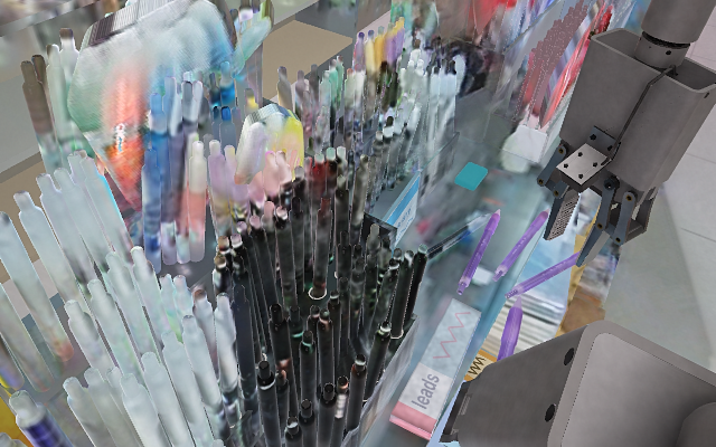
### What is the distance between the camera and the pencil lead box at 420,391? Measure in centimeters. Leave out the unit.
46.1

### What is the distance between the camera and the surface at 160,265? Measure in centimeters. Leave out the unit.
36.3

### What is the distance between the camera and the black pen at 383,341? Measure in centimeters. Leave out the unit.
33.6

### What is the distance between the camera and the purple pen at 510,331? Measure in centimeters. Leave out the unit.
38.8

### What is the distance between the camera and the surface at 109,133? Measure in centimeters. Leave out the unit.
28.9

